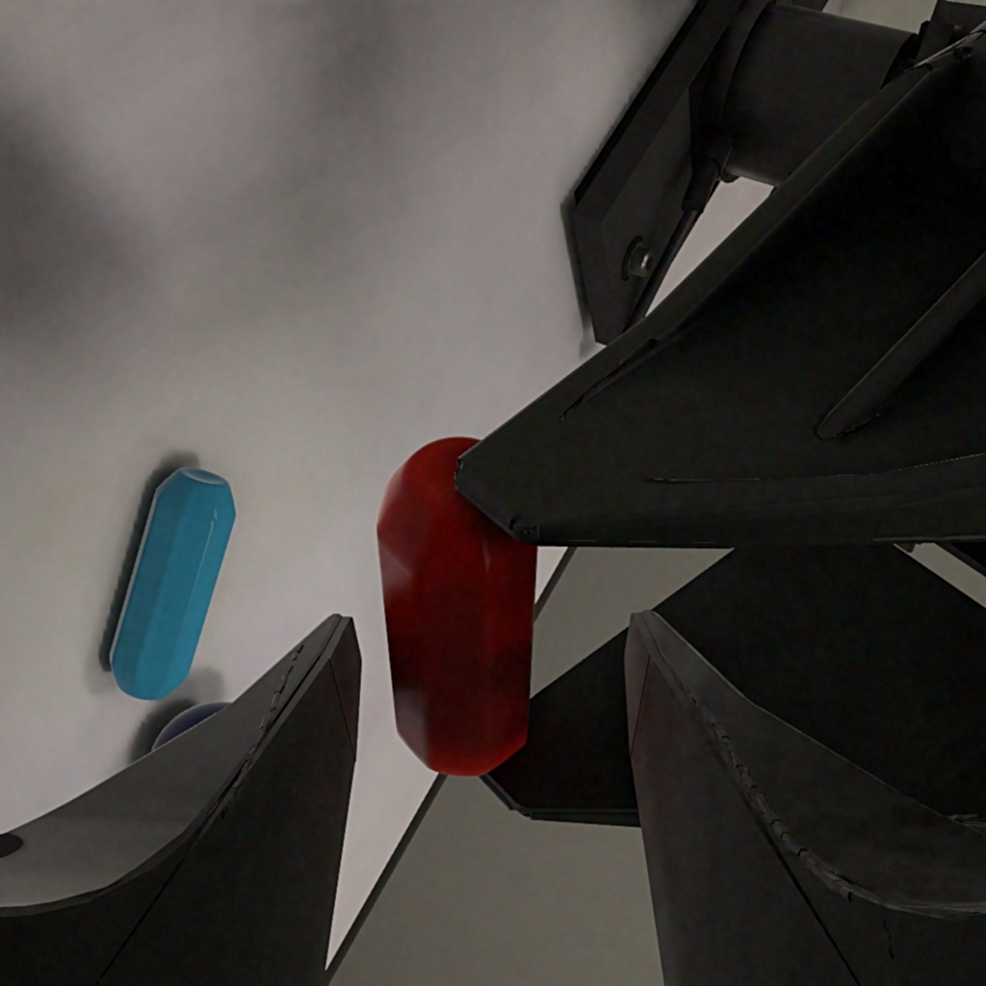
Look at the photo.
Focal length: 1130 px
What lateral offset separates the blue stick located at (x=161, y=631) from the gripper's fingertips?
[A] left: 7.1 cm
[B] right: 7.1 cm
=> A
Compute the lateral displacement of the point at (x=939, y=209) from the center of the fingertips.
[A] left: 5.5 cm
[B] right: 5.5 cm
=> B
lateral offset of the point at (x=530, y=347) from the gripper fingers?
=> right: 1.2 cm
